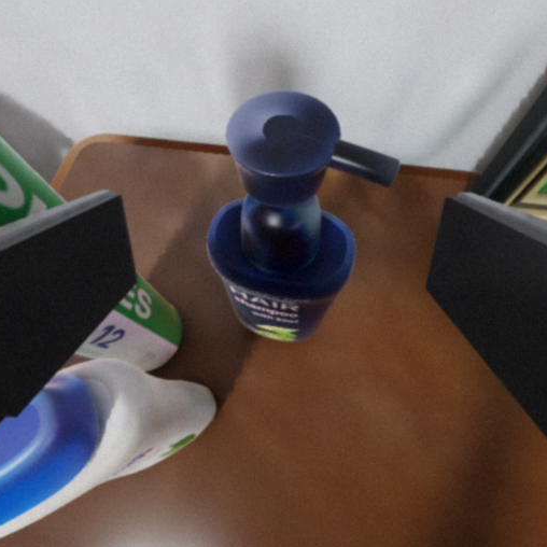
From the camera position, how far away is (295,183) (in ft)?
0.305

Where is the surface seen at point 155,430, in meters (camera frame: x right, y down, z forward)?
(-0.053, 0.069, 0.144)

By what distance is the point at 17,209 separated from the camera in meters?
0.109

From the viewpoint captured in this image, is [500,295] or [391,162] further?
[391,162]

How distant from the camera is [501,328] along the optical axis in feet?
0.212

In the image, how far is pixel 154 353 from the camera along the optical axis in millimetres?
270

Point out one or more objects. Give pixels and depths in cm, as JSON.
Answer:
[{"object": "dark blue pump bottle", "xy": [278, 312], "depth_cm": 19.7}]

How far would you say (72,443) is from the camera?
10.5 centimetres

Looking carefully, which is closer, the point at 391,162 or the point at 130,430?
the point at 391,162

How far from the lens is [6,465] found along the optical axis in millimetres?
93

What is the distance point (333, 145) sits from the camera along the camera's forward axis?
0.297 feet

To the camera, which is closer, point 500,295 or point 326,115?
point 500,295

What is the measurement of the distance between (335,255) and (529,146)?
223 mm

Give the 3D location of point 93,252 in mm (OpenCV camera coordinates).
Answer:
(-44, -5, 76)

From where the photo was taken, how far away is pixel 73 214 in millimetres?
69

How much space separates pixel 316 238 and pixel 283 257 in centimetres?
1.7

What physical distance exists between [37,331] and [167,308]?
22.5 cm
